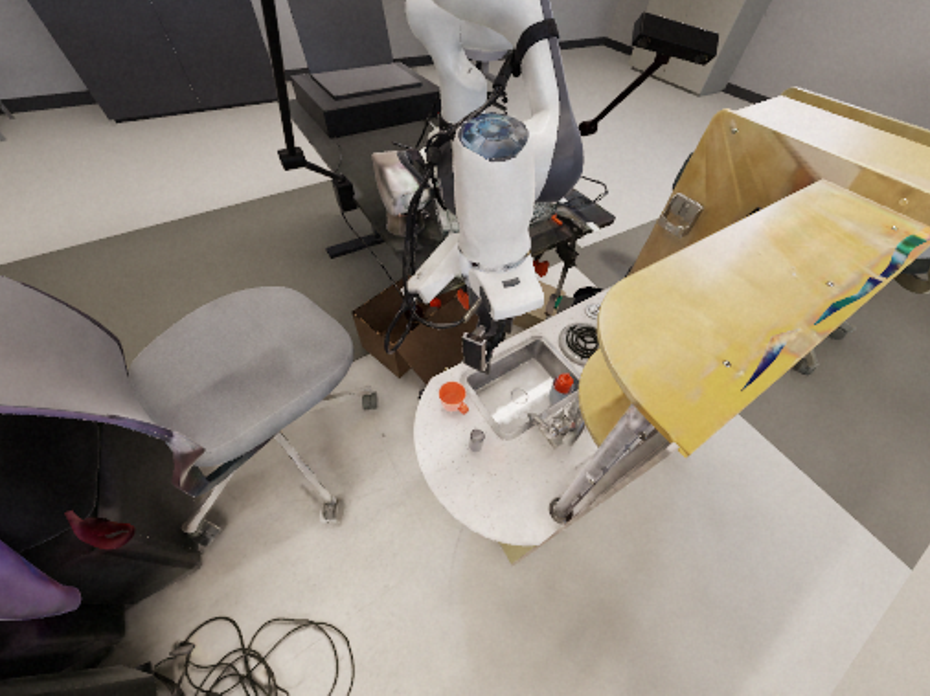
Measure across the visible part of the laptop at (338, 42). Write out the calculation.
Actual size ≈ 33.6 cm
Edges: (303, 54), (387, 28)
Apparent size = √((387 - 303)² + (54 - 28)²) = 88 px
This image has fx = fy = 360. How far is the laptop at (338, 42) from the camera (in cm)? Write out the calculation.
Depth = focal length · actual size / apparent size = 360 · 33.6 / 88 = 137.5 cm
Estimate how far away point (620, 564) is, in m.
1.076
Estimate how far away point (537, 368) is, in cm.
91.2
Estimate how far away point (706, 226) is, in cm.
80.0
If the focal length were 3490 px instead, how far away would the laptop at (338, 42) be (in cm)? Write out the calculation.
Depth = focal length · actual size / apparent size = 3490 · 33.6 / 88 = 1332.5 cm
